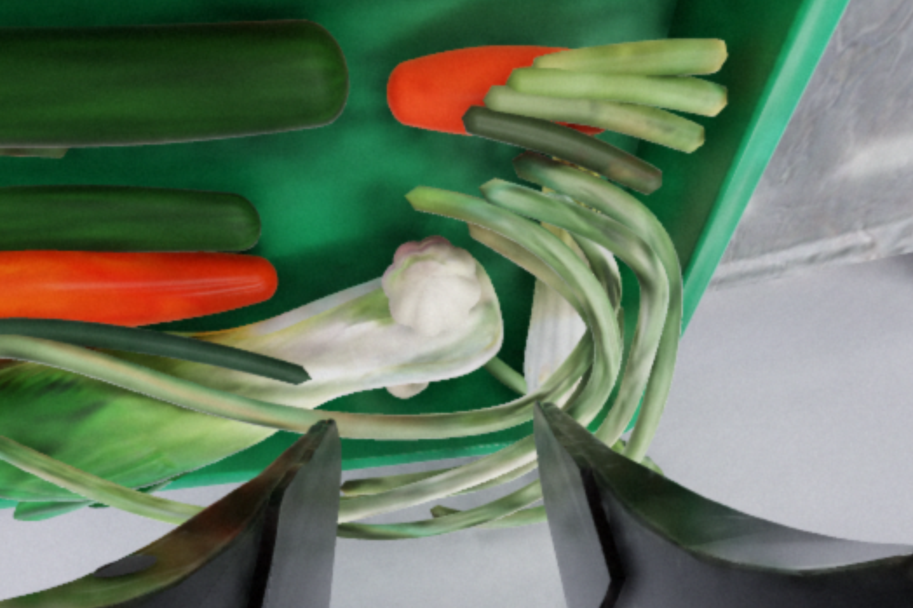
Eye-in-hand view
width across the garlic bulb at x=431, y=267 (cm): 3.3
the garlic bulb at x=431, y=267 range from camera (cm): 18.1
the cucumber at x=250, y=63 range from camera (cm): 15.1
